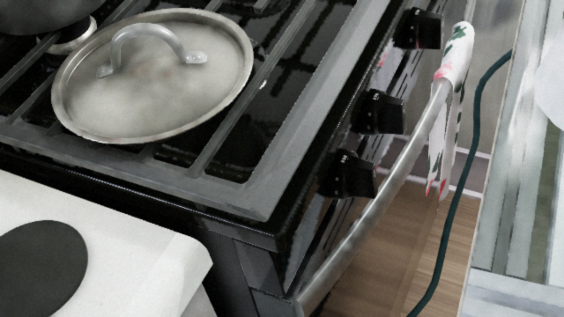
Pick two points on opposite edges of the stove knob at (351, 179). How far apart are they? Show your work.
Real span ≈ 4.8 cm
Edges: (351, 150), (351, 197)
Span in the image = 197 − 150 = 47 px
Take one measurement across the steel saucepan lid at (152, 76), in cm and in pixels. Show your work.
Real span ≈ 19.4 cm
Edges: (53, 110), (251, 44)
Span in the image = √((251 − 53)² + (110 − 44)²) = 209 px
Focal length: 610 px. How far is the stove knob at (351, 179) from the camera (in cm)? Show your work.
Depth = focal length × real span ÷ span in the image = 610 × 4.8 ÷ 47 = 62.3 cm
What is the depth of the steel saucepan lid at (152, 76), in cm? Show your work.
Depth = focal length × real span ÷ span in the image = 610 × 19.4 ÷ 209 = 56.6 cm
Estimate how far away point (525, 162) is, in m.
0.495
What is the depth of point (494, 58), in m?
1.273
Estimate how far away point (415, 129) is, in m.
0.710
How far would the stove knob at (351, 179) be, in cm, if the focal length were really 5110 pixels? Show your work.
Depth = focal length × real span ÷ span in the image = 5110 × 4.8 ÷ 47 = 521.9 cm
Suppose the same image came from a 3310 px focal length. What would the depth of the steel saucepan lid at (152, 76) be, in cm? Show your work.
Depth = focal length × real span ÷ span in the image = 3310 × 19.4 ÷ 209 = 307.2 cm
